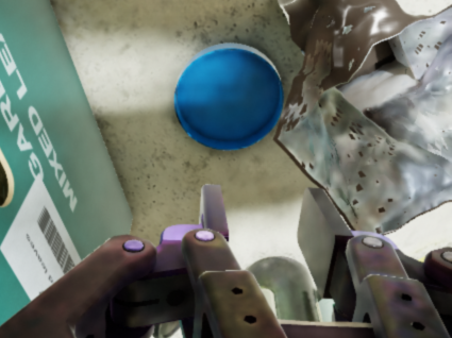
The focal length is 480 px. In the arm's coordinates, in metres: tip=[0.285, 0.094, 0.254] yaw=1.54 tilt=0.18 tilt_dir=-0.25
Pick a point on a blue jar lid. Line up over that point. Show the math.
Blue jar lid: pixel (227, 82)
Where the gripper would land: (233, 18)
Offset right in the picture ≈ 0.001 m
Offset up in the picture ≈ -0.054 m
Picture right, in the arm's axes = (cos(yaw), sin(yaw)) = (cos(1.54), sin(1.54)) = (0.031, 1.000)
Picture up, in the arm's axes = (-sin(yaw), cos(yaw)) = (-1.000, 0.031)
Move = offset right × picture right + offset up × picture up = 0.001 × (0.031, 1.000) + (-0.054) × (-1.000, 0.031) = (0.054, -0.001) m
Target = tip + move = (0.285, 0.094) + (0.054, -0.001) = (0.339, 0.093) m
Length of the move = √(0.054² + (-0.001)²) = 0.054 m
Lined up to begin with (within 0.02 m)? 0.054 ≥ 0.02, so no
